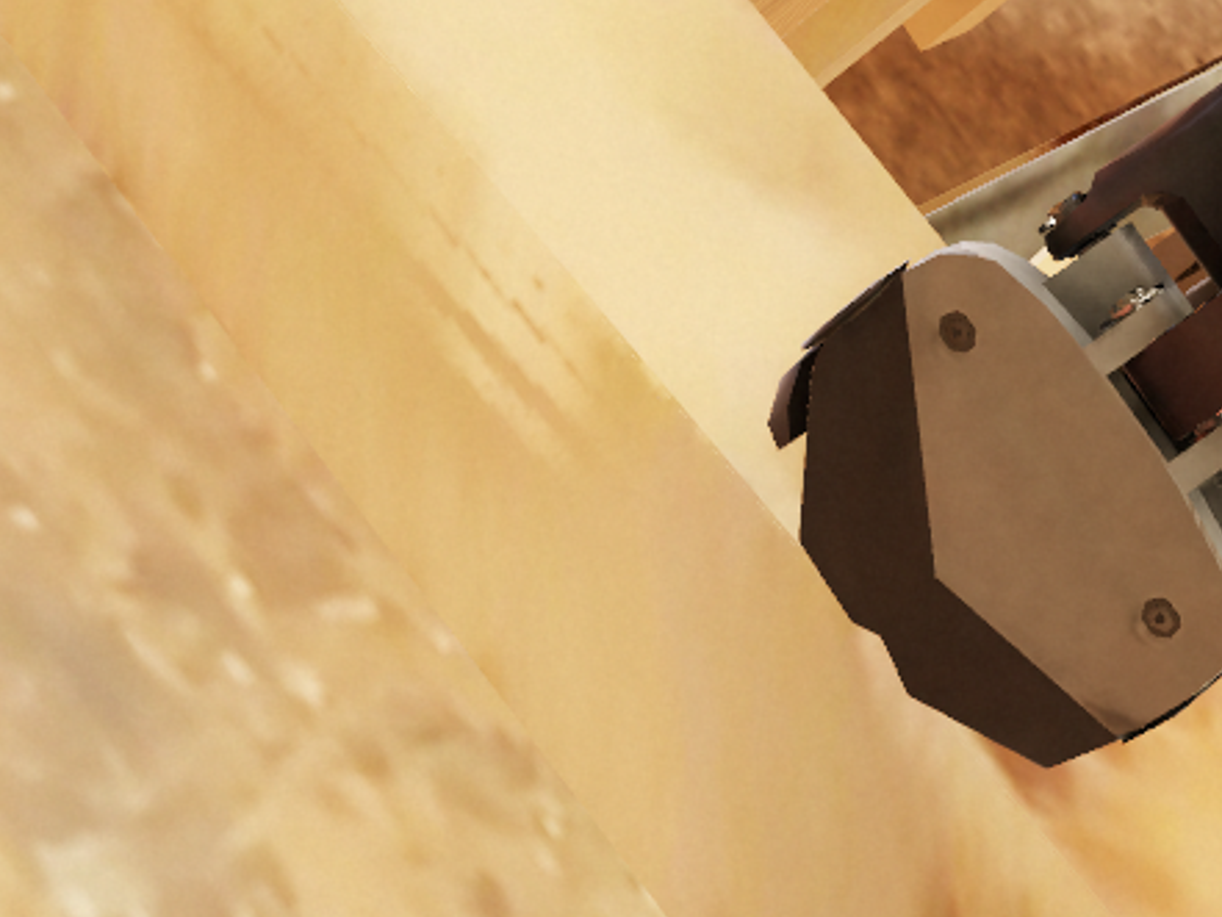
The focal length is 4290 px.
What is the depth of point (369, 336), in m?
0.566
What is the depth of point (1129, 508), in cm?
48.5
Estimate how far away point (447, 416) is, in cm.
56.4
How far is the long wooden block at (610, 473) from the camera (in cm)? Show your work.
True size ~ 8.5 cm
Edge pixels: (438, 612), (926, 221)
Size in pixels = sqrt((926 - 438)**2 + (612 - 221)**2) = 625 px
Distance = focal length * true size / size in pixels = 4290 * 8.5 / 625 = 58.3 cm
